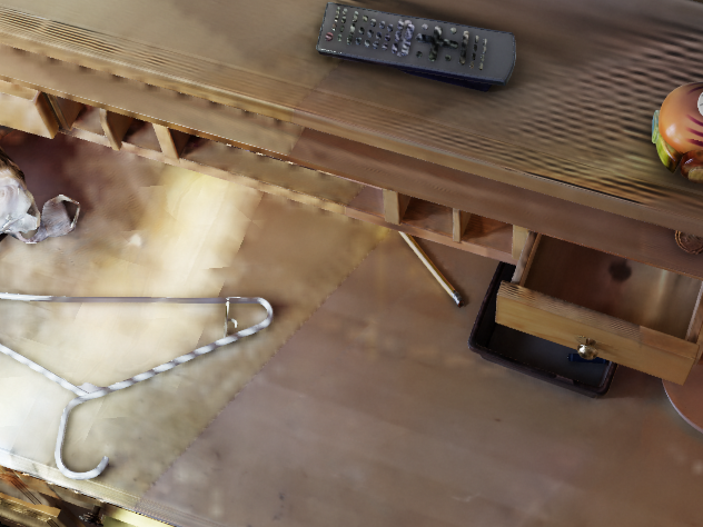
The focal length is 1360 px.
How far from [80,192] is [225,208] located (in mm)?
191

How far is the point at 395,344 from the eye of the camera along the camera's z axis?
163.1cm

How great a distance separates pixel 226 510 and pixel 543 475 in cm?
36.4

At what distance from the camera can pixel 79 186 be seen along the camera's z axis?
5.767ft

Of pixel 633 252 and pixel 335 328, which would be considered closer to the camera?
pixel 633 252

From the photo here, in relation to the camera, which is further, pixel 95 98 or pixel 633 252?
pixel 95 98

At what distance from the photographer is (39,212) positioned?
169.4 centimetres

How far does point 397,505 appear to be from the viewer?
1.55 metres

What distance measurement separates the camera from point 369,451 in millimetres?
1575

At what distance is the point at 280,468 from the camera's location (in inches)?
61.99

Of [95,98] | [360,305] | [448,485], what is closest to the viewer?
[95,98]

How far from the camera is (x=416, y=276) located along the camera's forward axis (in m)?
1.67

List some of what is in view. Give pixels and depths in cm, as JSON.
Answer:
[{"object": "dark grey remote control", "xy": [349, 30], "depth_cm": 130.6}, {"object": "white clothes hanger", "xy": [88, 390], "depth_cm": 162.8}]

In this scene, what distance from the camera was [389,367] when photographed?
1.62 metres

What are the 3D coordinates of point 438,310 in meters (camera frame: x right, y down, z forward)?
(0.106, 0.057, 1.646)

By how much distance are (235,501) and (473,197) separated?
1.623ft

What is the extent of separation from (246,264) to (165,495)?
305 mm

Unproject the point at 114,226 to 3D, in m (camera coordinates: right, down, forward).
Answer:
(-0.301, -0.047, 1.729)
